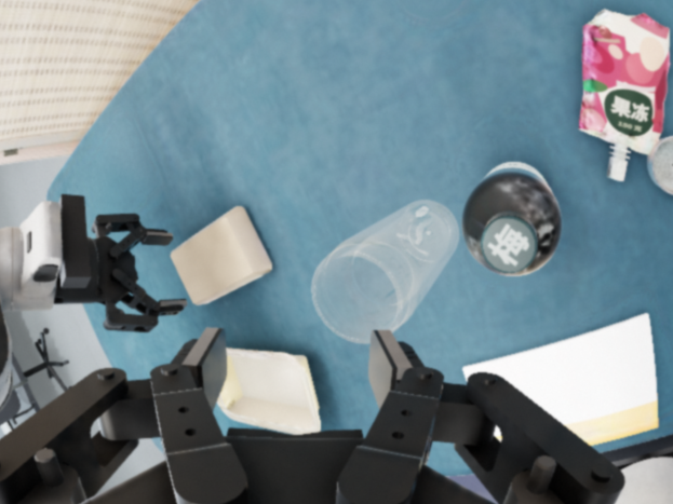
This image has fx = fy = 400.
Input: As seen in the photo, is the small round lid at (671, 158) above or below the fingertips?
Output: Above.
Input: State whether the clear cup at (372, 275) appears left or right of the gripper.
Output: Right.
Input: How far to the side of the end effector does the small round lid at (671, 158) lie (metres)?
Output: Right by 0.320 m.
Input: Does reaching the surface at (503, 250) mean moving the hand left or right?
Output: Right.
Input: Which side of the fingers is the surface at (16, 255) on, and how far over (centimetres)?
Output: Left by 27.1 cm.
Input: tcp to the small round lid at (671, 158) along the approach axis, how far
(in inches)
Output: About 4.0 in.
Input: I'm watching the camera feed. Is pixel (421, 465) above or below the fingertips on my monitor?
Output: Below.
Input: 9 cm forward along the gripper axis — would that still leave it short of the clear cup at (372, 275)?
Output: Yes.
